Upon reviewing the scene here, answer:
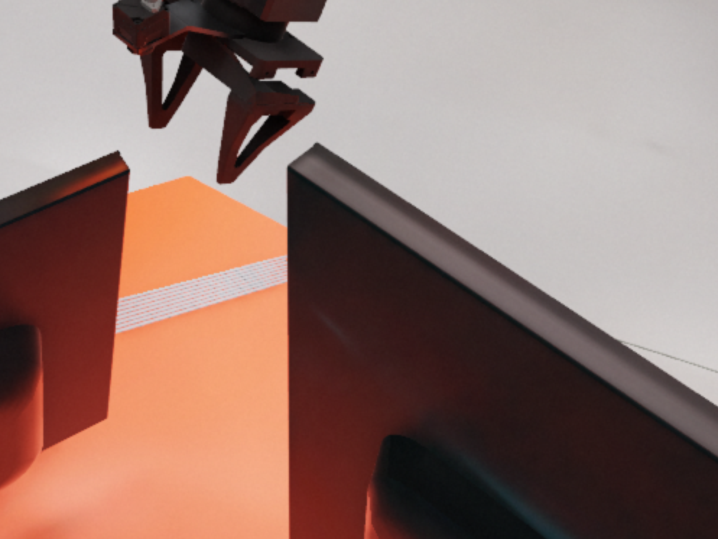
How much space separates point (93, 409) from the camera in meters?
0.844

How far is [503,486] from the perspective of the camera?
1.847ft

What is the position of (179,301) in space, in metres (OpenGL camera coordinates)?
(-0.134, -0.024, -1.029)

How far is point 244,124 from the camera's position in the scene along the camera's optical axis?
2.845 feet

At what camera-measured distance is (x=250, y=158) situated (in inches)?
36.03

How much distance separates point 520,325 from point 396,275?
0.059 meters

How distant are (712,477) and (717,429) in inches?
0.63

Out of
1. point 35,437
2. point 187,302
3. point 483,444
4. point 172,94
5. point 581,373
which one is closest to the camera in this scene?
point 581,373

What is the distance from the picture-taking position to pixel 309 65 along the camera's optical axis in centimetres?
88.6

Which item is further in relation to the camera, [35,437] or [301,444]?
[35,437]

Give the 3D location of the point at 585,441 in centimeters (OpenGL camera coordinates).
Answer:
(8.3, -6.3, -50.3)

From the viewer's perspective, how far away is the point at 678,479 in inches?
18.80

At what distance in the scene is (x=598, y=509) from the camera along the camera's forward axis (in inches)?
20.60

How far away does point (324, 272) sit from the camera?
0.565 metres

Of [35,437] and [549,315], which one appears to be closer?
[549,315]

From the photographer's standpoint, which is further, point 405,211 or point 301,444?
point 301,444

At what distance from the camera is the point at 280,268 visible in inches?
41.62

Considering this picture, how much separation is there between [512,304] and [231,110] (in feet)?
1.346

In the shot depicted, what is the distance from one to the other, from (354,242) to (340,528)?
219 mm

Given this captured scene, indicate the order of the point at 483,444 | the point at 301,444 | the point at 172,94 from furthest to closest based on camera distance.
the point at 172,94 → the point at 301,444 → the point at 483,444

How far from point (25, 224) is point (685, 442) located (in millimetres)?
313

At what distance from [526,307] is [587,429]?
5.0cm

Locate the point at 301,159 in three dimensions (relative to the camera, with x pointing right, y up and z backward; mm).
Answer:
(-23, 43, -541)
